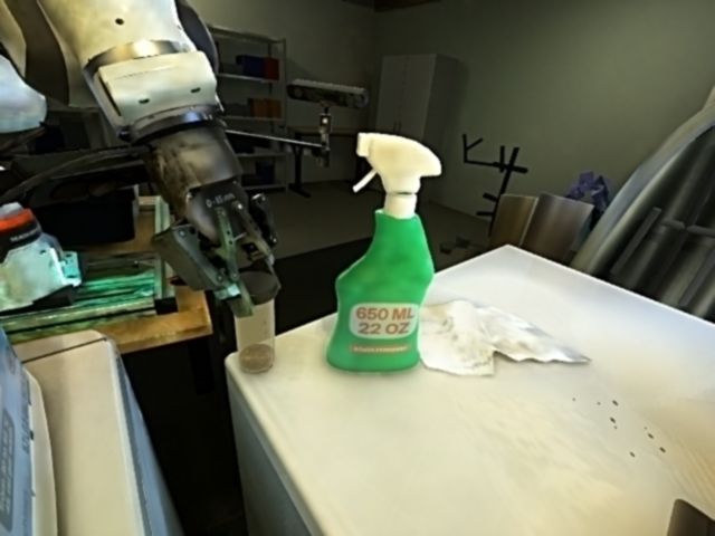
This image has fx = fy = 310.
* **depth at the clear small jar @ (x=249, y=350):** 338 mm.
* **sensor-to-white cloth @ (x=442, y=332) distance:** 452 mm.
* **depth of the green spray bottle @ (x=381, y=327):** 354 mm.
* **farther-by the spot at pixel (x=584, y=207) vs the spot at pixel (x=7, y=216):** 371 mm.
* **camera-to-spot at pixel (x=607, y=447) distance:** 324 mm.
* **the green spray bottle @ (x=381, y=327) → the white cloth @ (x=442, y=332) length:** 140 mm.
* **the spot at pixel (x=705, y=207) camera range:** 775 mm.
